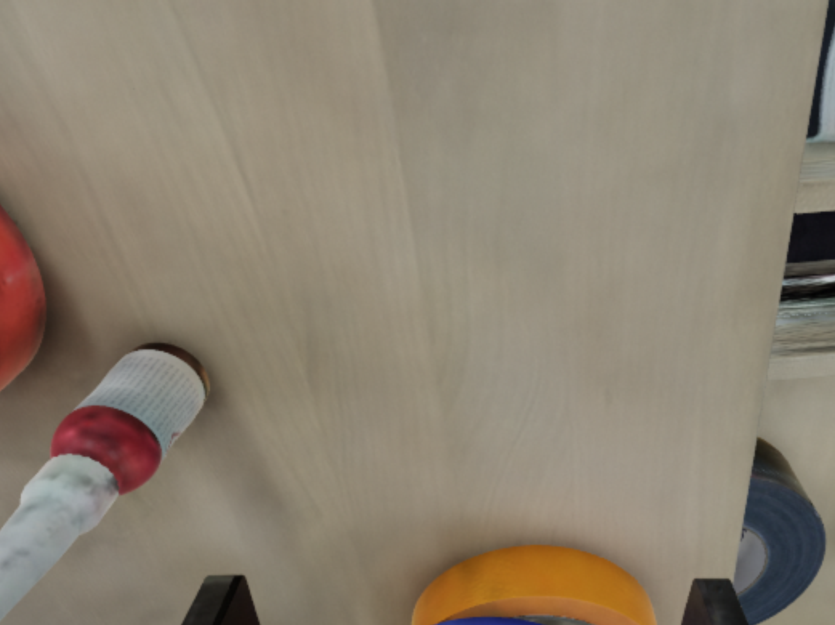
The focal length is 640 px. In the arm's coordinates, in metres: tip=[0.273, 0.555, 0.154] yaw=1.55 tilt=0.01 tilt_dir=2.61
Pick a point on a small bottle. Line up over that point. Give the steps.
Small bottle: pixel (125, 423)
Spot straight below the gripper: (478, 360)
Gap right in the image ≈ -0.092 m
Gap up in the image ≈ 0.005 m (measured parallel to the ground, though from here the point appears below the landing spot)
Image right, in the arm's axes = (cos(yaw), sin(yaw)) = (cos(1.55), sin(1.55)) = (0.021, 1.000)
Image up, in the arm's axes = (-sin(yaw), cos(yaw)) = (-1.000, 0.021)
Move = gap right × image right + gap up × image up = -0.092 × (0.021, 1.000) + 0.005 × (-1.000, 0.021) = (-0.007, -0.092) m
Goal = tip + move = (0.273, 0.555) + (-0.007, -0.092) = (0.266, 0.463) m
Distance to move = √((-0.007)² + (-0.092)²) = 0.092 m
Lined up to begin with (within 0.02 m)? 0.092 ≥ 0.02, so no
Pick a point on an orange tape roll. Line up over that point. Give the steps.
Orange tape roll: pixel (605, 595)
Spot straight below the gripper: (478, 360)
Gap right in the image ≈ 0.046 m
Gap up in the image ≈ -0.089 m
Image right, in the arm's axes = (cos(yaw), sin(yaw)) = (cos(1.55), sin(1.55)) = (0.021, 1.000)
Image up, in the arm's axes = (-sin(yaw), cos(yaw)) = (-1.000, 0.021)
Move = gap right × image right + gap up × image up = 0.046 × (0.021, 1.000) + (-0.089) × (-1.000, 0.021) = (0.090, 0.044) m
Goal = tip + move = (0.273, 0.555) + (0.090, 0.044) = (0.363, 0.599) m
Distance to move = √(0.090² + 0.044²) = 0.100 m
Lined up to begin with (within 0.02 m)? 0.100 ≥ 0.02, so no
